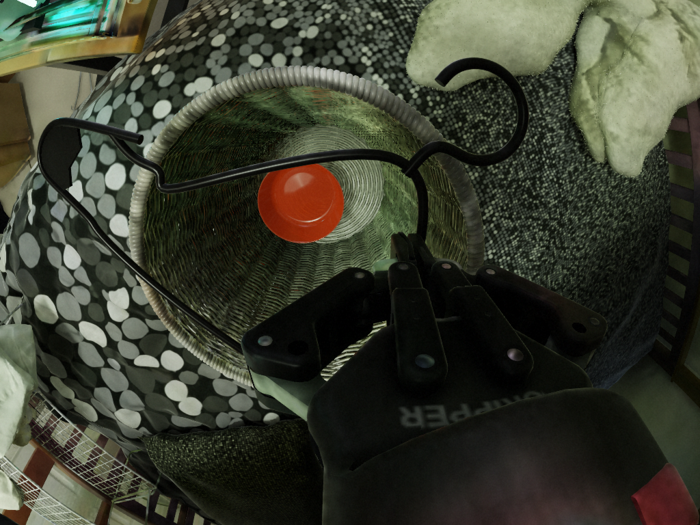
[request] Depth reading at the black hanger at 53,145 (inches)?
[reply] About 5.0 in from the camera.
[request] Depth reading at the red bowl at 282,195 (inches)?
[reply] About 17.5 in from the camera.
[request] Depth reading at the spot at 119,439 (inches)?
[reply] About 26.9 in from the camera.
[request] Depth reading at the spot at 233,63 (inches)?
[reply] About 14.5 in from the camera.
